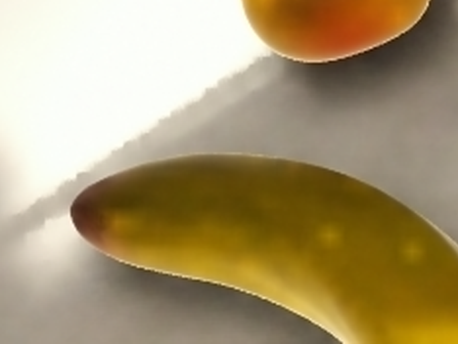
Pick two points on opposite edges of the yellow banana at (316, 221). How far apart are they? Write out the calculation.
Physical span ≈ 3.6 cm
Edges: (285, 306), (335, 172)
Span in the image = √((335 − 285)² + (306 − 172)²) = 143 px
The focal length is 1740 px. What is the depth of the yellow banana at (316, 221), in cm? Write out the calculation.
Distance = focal length × physical span / span in the image = 1740 × 3.6 / 143 = 43.8 cm
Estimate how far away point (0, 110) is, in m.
0.593
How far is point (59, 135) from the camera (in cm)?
56.7
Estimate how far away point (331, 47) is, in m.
0.512
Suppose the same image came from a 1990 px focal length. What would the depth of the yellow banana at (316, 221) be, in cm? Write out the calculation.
Distance = focal length × physical span / span in the image = 1990 × 3.6 / 143 = 50.1 cm
